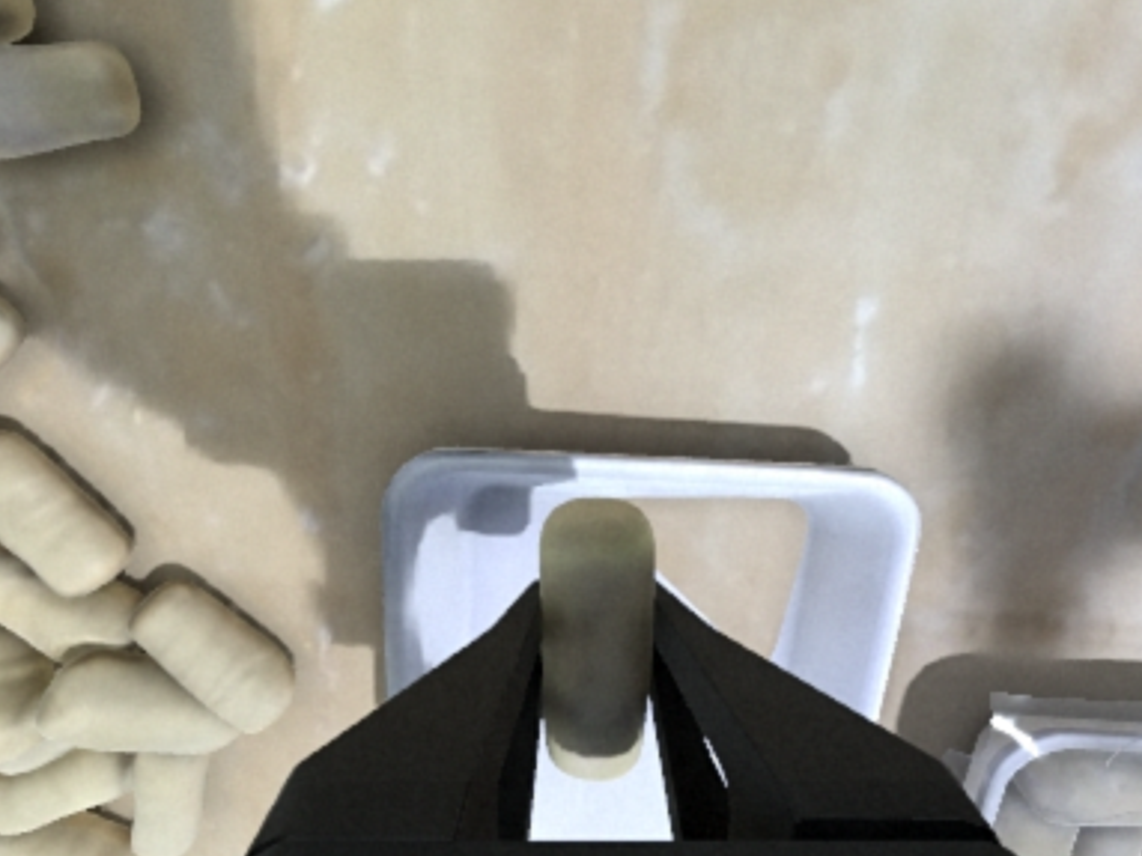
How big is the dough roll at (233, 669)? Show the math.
Real size ≈ 6.4 cm
Opposite edges: (146, 599), (283, 709)
Size in the image = √((283 − 146)² + (709 − 599)²) = 176 px
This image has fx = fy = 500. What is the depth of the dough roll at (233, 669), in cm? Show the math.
Depth = focal length × real size / size in the image = 500 × 6.4 / 176 = 18.2 cm
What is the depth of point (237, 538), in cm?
19.2
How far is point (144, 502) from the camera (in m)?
0.19
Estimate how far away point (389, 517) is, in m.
0.16
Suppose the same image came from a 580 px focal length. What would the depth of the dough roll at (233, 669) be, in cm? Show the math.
Depth = focal length × real size / size in the image = 580 × 6.4 / 176 = 21.1 cm
